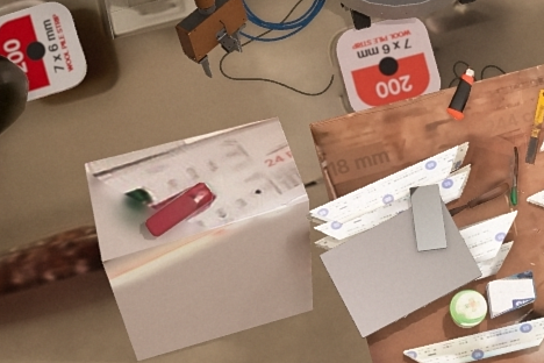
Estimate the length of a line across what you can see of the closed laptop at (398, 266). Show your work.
True size: about 31.9 cm
Edges: (340, 297), (461, 233)
Size in pixels = sqrt((461 - 340)^2 + (297 - 233)^2) = 137 px
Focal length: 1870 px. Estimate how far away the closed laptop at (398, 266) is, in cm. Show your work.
Depth = focal length * true size / size in pixels = 1870 * 31.9 / 137 = 435.4 cm
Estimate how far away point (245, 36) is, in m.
5.380
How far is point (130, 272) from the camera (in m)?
4.585
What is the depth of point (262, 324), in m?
5.233
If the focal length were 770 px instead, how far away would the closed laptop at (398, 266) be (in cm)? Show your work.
Depth = focal length * true size / size in pixels = 770 * 31.9 / 137 = 179.3 cm
